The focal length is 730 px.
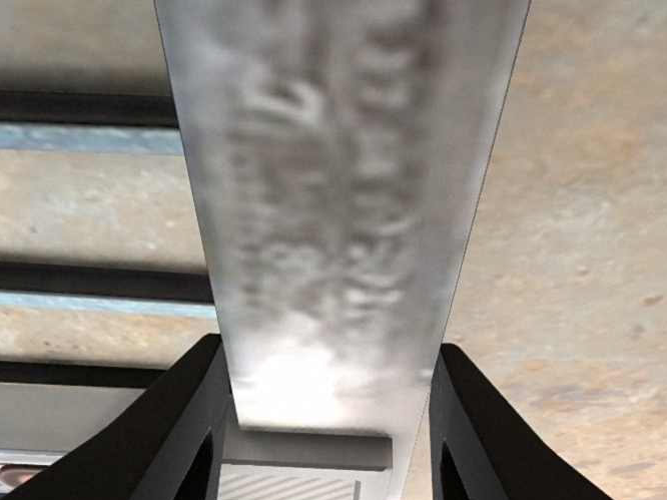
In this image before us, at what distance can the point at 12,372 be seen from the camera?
0.298 meters

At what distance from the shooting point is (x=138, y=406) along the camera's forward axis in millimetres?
86

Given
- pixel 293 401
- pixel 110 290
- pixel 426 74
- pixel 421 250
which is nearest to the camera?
pixel 426 74

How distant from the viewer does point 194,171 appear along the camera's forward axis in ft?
0.265

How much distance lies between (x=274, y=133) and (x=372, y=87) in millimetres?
12

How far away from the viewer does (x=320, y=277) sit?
0.315 feet

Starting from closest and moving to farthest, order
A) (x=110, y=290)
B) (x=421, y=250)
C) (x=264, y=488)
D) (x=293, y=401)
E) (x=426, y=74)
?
(x=426, y=74)
(x=421, y=250)
(x=293, y=401)
(x=264, y=488)
(x=110, y=290)

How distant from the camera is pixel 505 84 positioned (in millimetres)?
70

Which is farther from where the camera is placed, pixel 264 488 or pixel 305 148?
pixel 264 488

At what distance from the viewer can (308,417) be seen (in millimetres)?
130

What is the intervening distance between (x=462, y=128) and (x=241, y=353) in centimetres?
5.5

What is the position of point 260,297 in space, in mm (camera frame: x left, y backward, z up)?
(10, -100, -6)

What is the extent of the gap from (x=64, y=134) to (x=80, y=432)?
0.078 metres

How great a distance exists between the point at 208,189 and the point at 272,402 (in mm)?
54

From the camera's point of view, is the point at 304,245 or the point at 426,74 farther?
the point at 304,245

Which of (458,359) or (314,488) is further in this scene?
(314,488)

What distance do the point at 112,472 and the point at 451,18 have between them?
5.3 centimetres

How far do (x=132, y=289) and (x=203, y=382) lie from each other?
152 millimetres

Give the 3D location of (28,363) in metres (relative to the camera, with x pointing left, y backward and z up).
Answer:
(0.127, -0.301, -0.047)

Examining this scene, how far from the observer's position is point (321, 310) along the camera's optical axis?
0.335 feet

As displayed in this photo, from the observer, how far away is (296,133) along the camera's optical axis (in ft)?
0.248

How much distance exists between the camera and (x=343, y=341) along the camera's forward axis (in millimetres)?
109

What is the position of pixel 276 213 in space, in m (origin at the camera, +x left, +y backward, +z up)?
(0.007, -0.086, 0.004)
